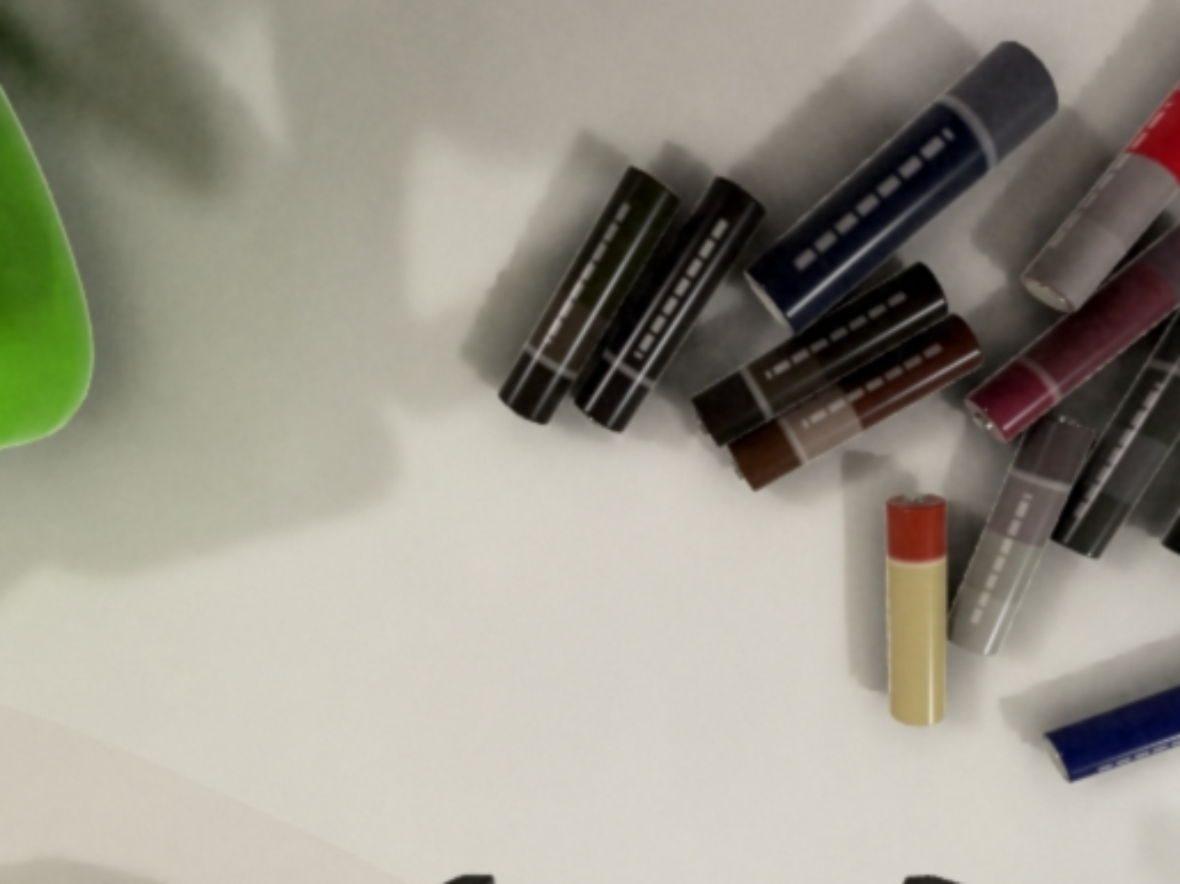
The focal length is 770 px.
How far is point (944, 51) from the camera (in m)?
0.122
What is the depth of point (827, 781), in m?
0.163
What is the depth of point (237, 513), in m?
0.150
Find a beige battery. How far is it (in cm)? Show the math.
Pixel: (910, 667)
Opposite edges: (914, 491), (914, 725)
Size in the image = 725 - 491 = 234 px
Real size ≈ 4.5 cm
Distance = focal length * real size / size in the image = 770 * 4.5 / 234 = 14.8 cm
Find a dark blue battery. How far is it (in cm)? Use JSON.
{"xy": [1070, 747], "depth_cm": 14.8}
